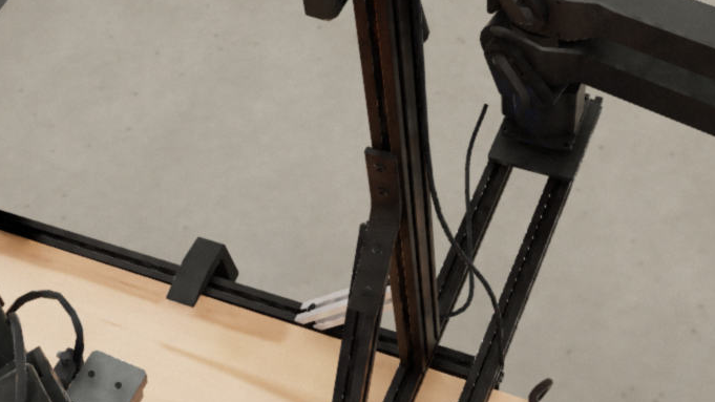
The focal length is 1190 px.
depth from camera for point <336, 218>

Approx. 6.9 ft

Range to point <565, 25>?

Approx. 3.0 ft

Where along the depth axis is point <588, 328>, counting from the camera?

Approx. 6.3 ft

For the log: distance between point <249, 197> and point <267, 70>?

Approx. 1.0 ft

